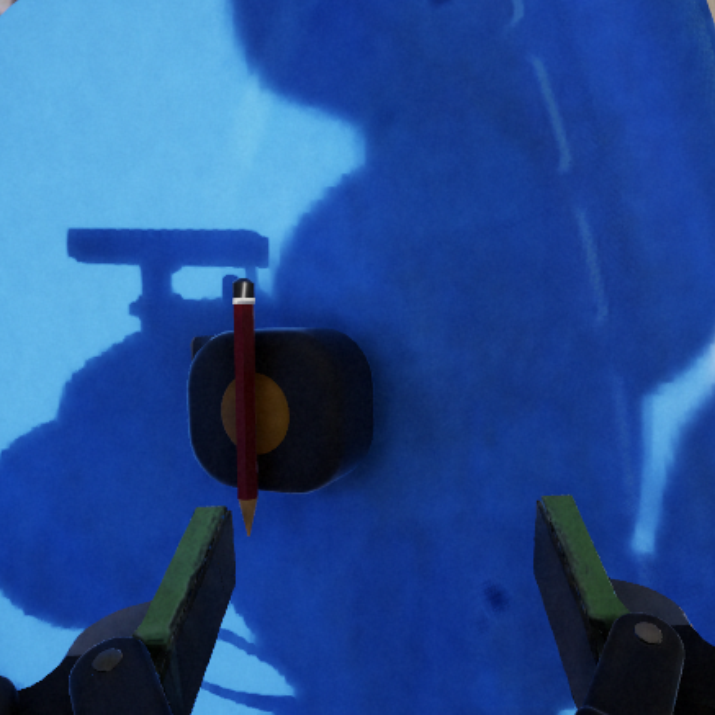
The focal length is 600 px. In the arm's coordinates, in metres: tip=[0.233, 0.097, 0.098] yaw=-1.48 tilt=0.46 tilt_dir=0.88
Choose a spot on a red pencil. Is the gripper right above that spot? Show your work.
Red pencil: pixel (241, 292)
Spot straight below the gripper: (453, 452)
Offset right in the image ≈ -0.066 m
Offset up in the image ≈ 0.062 m
Image right, in the arm's axes = (cos(yaw), sin(yaw)) = (cos(-1.48), sin(-1.48)) = (0.091, -0.996)
Image up, in the arm's axes = (-sin(yaw), cos(yaw)) = (0.996, 0.091)
Move = offset right × image right + offset up × image up = -0.066 × (0.091, -0.996) + 0.062 × (0.996, 0.091) = (0.056, 0.071) m
New position = tip + move = (0.233, 0.097) + (0.056, 0.071) = (0.289, 0.168) m
Length of the move = √(0.056² + 0.071²) = 0.090 m
Lined up (within 0.02 m)? 0.090 ≥ 0.02, so no
